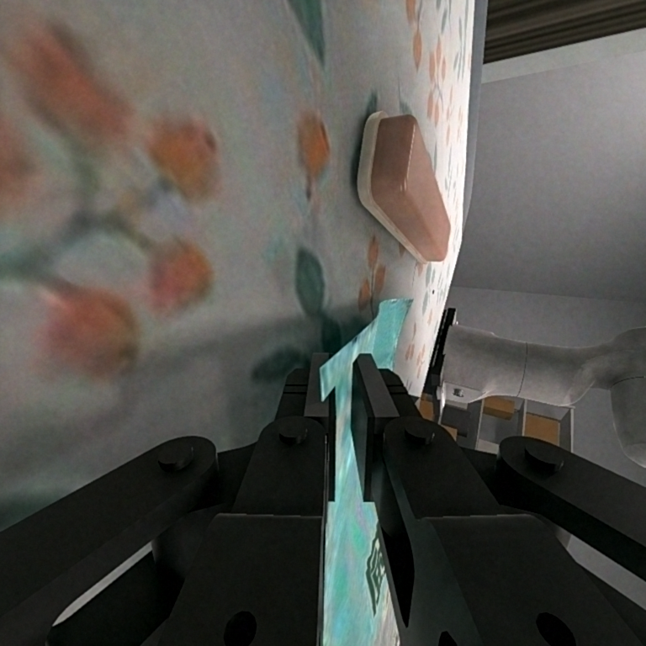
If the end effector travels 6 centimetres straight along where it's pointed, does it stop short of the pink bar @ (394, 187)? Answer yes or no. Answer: yes
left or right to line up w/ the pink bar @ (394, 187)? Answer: right
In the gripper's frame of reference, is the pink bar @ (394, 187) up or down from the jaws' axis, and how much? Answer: 6.9 centimetres up
